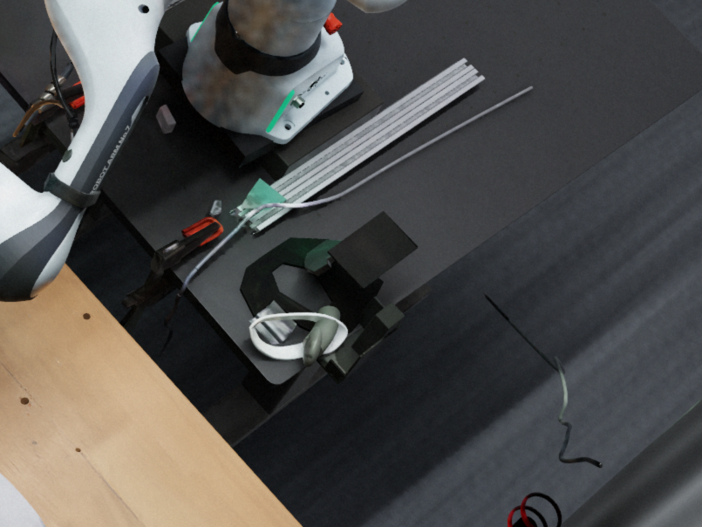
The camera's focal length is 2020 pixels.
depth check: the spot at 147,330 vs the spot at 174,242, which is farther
It would be the spot at 147,330.

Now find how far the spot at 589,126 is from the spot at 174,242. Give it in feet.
I get 2.2 feet.

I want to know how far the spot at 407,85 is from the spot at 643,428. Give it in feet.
3.8 feet or so.

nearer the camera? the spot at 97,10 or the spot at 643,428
It looks like the spot at 97,10 is nearer.

